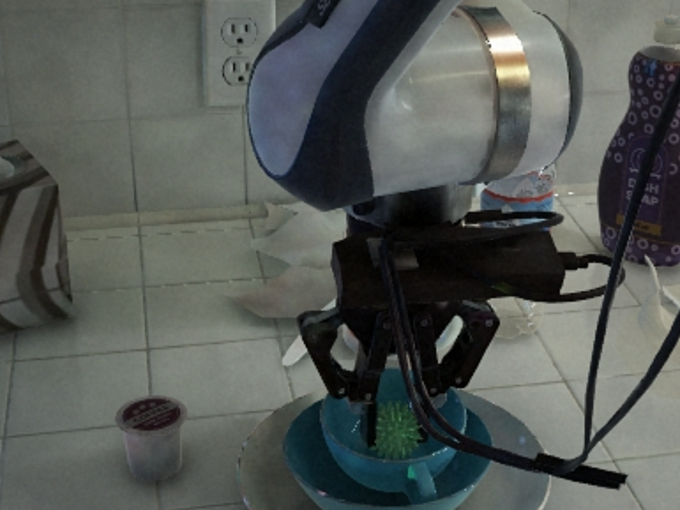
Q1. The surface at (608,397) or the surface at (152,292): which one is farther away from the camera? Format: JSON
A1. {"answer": "surface at (152,292)"}

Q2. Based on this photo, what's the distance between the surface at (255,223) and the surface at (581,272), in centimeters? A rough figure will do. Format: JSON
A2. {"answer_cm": 34}

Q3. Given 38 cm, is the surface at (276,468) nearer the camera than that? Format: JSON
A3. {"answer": false}

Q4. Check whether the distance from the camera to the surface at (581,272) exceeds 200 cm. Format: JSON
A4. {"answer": false}

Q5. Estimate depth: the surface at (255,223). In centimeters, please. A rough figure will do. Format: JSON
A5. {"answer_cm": 130}

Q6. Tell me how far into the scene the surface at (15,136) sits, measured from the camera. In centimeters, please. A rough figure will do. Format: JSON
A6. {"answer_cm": 124}

